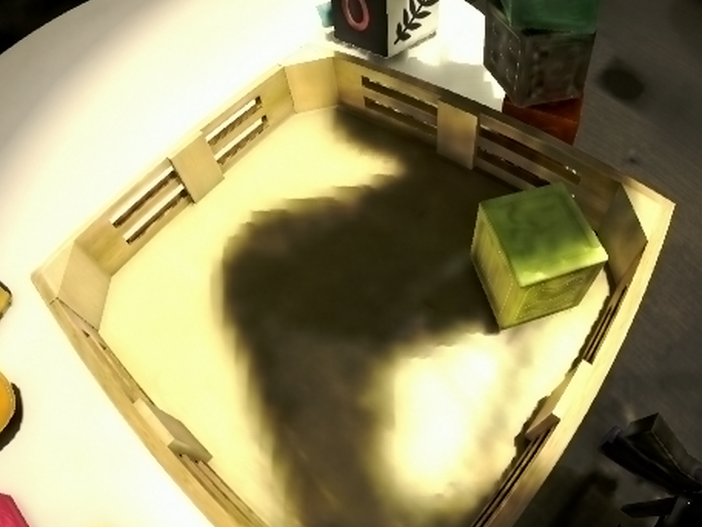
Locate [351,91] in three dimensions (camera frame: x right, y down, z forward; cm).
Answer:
(0.3, -13.5, 34.3)

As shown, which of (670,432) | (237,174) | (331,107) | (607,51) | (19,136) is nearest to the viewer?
(670,432)

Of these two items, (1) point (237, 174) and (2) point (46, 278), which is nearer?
(2) point (46, 278)

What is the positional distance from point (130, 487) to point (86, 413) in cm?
5.9

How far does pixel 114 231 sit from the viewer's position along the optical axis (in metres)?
0.28

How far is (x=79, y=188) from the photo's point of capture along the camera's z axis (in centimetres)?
36.0

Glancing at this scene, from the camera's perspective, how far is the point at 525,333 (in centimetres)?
24.5

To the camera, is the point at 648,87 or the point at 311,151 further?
the point at 648,87

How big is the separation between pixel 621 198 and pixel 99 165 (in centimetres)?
41.7

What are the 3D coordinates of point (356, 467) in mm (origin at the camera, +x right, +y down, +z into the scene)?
(5, 103, 216)

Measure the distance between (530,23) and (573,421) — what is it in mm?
209

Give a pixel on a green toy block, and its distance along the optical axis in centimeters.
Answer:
[551, 242], 21.5 centimeters

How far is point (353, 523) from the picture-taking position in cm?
20.1

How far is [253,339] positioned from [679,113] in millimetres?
1741

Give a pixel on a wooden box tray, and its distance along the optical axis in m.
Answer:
(305,264), 0.285 m

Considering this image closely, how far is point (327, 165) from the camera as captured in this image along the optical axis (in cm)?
32.9

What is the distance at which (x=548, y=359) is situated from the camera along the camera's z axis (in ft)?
0.77

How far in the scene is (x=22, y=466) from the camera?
226mm

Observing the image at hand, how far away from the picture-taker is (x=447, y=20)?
1.426 ft
